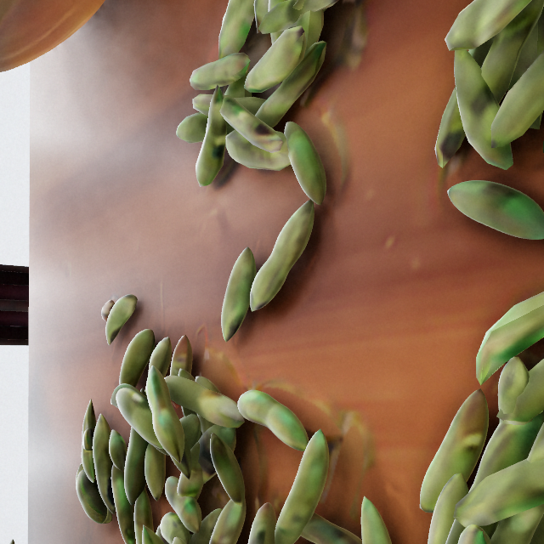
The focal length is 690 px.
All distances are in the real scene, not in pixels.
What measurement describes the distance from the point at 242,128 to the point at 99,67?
6.21 inches

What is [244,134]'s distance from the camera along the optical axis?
22.2 centimetres

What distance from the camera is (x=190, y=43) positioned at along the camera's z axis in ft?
0.906

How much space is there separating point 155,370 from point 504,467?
13.4 cm

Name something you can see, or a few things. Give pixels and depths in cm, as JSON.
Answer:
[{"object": "green pod", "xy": [235, 289], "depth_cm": 22.5}]

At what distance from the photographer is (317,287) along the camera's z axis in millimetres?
206

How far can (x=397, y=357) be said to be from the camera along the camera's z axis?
18.0cm

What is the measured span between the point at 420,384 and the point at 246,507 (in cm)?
8.5

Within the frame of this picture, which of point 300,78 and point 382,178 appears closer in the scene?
point 382,178

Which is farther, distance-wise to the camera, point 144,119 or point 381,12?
point 144,119

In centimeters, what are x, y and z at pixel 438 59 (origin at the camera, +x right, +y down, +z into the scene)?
(4.3, -5.5, 17.7)

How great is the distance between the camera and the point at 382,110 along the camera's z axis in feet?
0.625

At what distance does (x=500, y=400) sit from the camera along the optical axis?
141 mm

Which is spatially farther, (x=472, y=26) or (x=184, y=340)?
(x=184, y=340)

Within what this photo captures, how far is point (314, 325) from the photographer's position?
0.206 meters

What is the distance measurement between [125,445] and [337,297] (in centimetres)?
13.8

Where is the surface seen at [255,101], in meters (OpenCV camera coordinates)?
(-0.006, -0.057, 0.229)

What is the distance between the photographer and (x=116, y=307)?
29.7 cm
